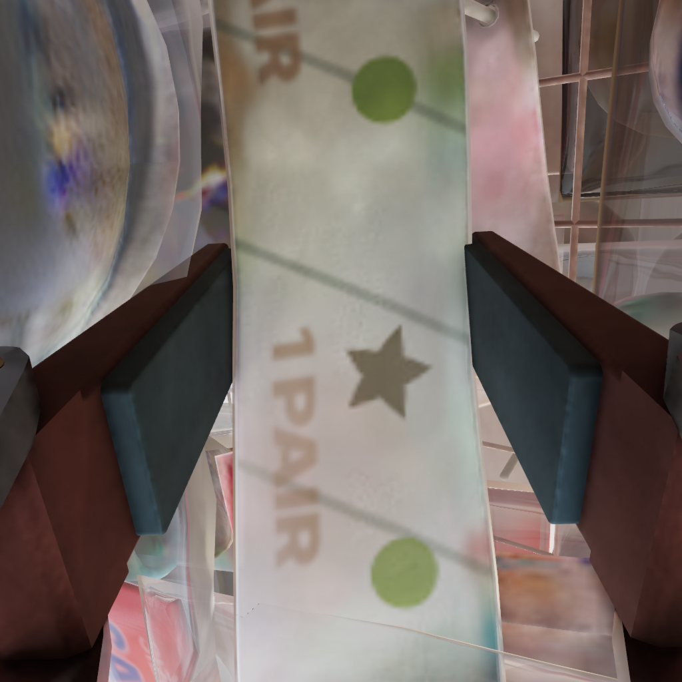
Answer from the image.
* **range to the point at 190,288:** 8.1cm
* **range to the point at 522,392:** 6.7cm
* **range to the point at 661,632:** 4.6cm
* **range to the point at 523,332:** 6.5cm
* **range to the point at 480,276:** 8.7cm
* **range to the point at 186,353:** 7.0cm
